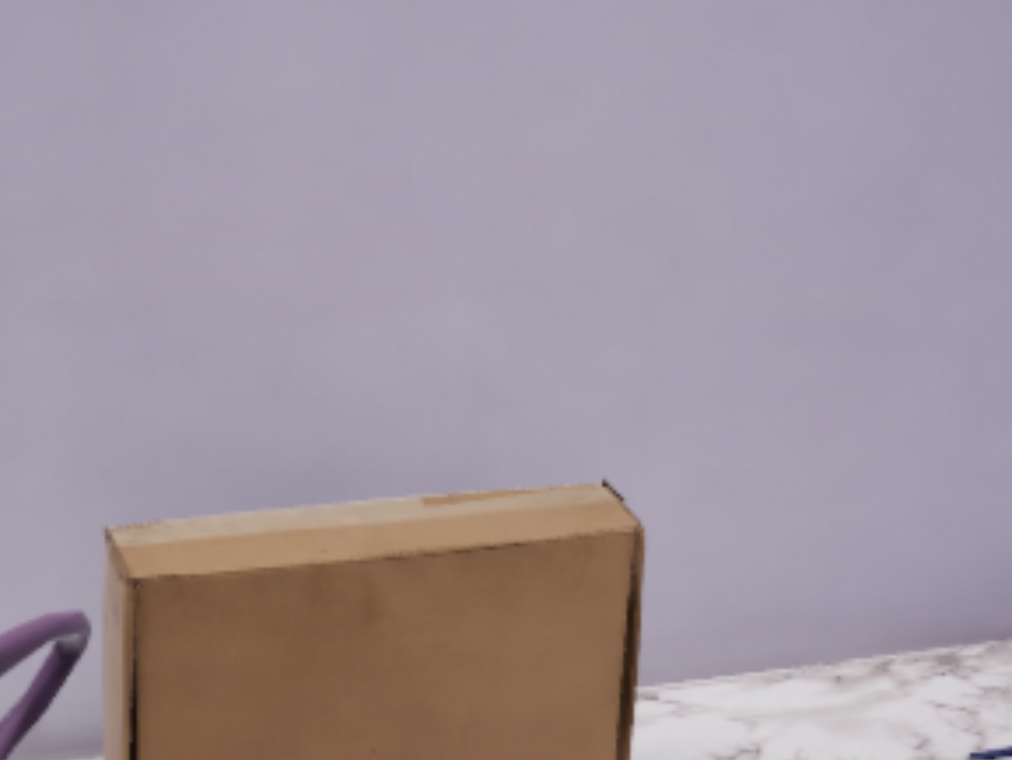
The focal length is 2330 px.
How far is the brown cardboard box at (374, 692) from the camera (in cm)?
118.2
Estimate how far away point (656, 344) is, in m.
1.33
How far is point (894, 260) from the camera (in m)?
1.37
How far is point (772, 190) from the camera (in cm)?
132.0
